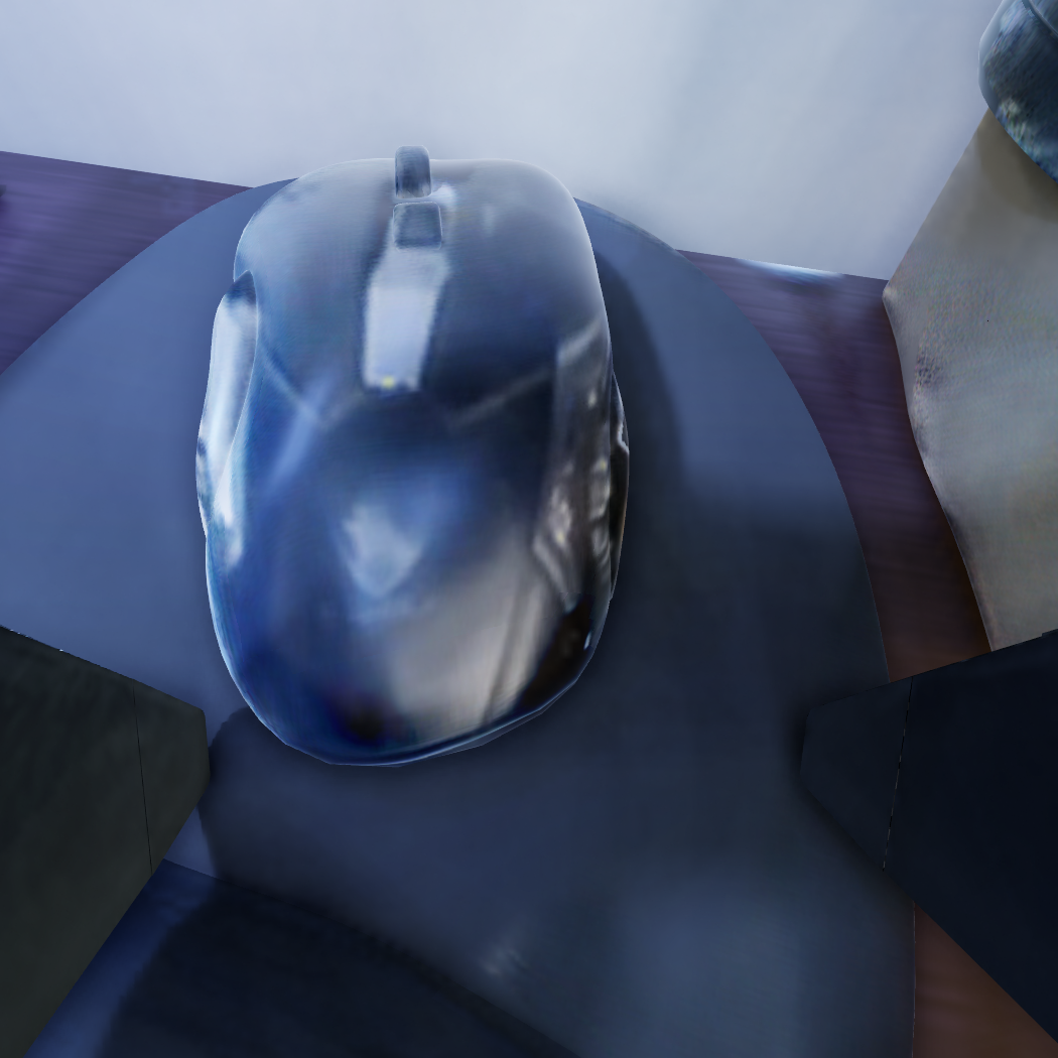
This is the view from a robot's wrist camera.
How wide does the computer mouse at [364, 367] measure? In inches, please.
~2.4 in
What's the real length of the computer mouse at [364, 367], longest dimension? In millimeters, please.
~101 mm
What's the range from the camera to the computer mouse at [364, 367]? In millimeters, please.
~62 mm
